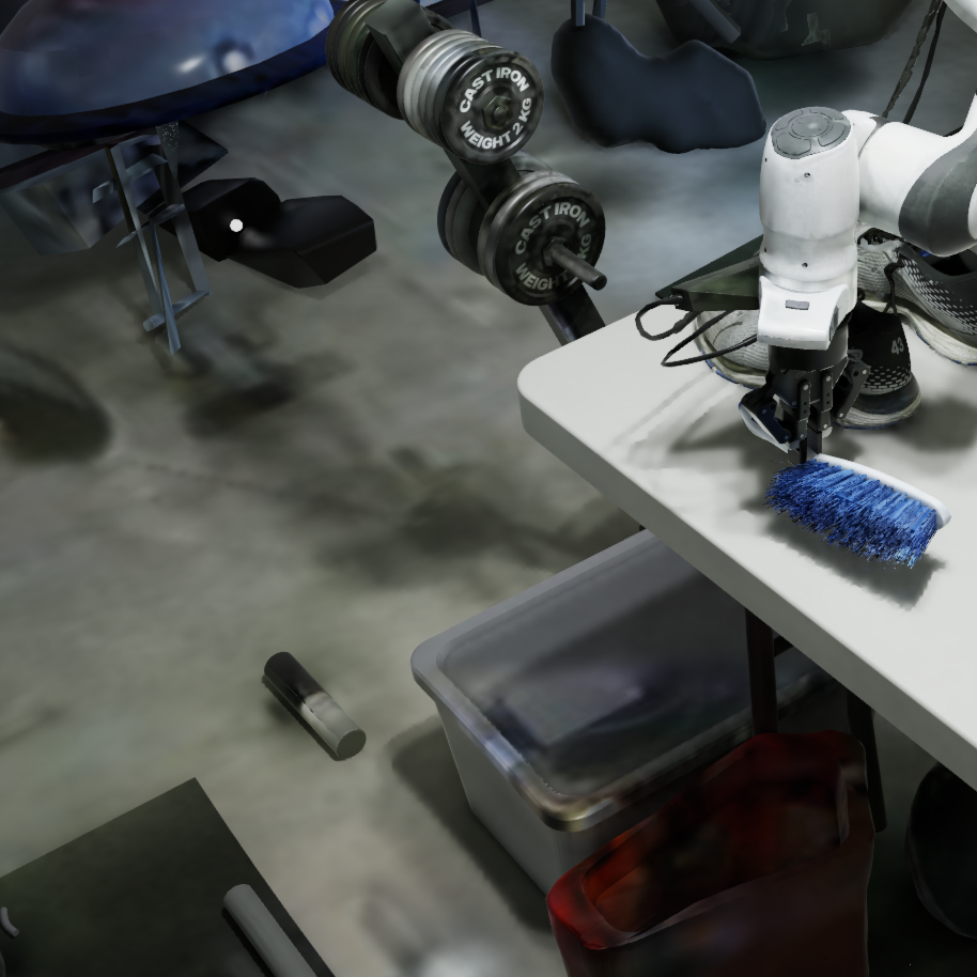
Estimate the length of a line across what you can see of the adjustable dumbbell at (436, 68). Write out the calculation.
True size ≈ 12.1 cm
Opposite edges: (408, 125), (456, 29)
Apparent size = sqrt((456 - 408)^2 + (125 - 29)^2) = 107 px
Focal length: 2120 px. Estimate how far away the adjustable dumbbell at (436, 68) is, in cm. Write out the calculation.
Depth = focal length * true size / apparent size = 2120 * 12.1 / 107 = 239.7 cm
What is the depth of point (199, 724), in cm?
311.1
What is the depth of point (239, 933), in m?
2.78
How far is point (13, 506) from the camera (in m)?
3.56
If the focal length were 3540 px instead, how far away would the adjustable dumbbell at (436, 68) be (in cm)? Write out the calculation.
Depth = focal length * true size / apparent size = 3540 * 12.1 / 107 = 400.3 cm
